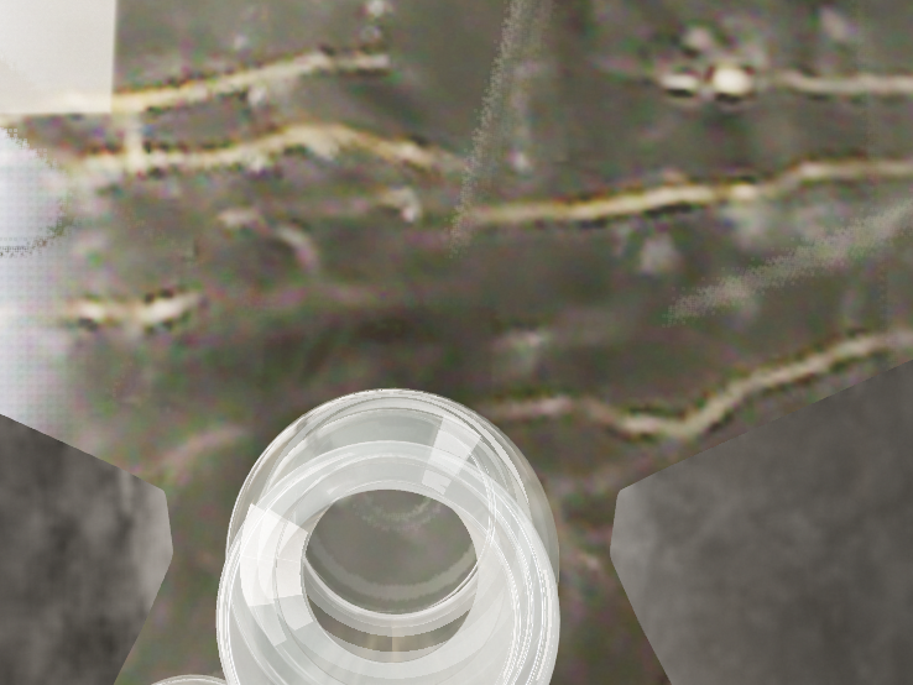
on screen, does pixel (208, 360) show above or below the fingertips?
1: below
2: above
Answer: 2
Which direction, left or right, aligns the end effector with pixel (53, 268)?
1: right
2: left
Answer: 2
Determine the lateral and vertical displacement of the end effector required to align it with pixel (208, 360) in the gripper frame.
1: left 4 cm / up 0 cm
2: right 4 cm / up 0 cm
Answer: 1
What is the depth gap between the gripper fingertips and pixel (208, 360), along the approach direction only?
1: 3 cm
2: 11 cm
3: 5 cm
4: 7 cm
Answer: 3
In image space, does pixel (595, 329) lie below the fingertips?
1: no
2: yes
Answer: 1
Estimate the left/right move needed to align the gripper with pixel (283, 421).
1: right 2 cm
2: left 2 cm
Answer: 2
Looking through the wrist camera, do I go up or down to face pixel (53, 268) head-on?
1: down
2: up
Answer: 2
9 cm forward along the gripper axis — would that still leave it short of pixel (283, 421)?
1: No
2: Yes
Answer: 1
